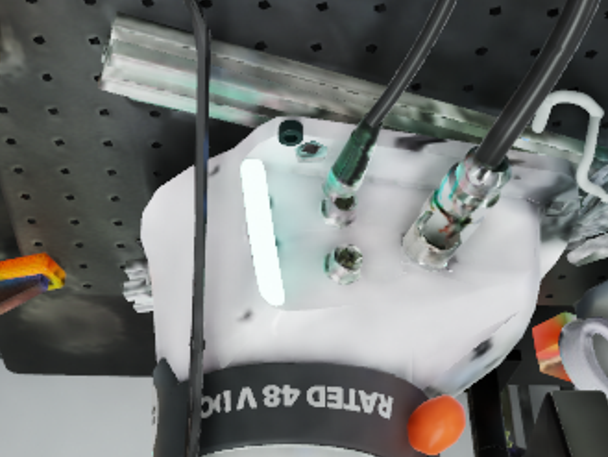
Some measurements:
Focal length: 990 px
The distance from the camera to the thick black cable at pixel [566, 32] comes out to 15.1 inches.
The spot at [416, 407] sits 17.5 inches from the camera.
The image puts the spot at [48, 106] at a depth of 19.2 inches.
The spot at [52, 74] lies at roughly 18.5 inches from the camera.
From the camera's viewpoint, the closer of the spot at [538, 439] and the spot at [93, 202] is the spot at [538, 439].
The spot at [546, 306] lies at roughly 27.8 inches from the camera.
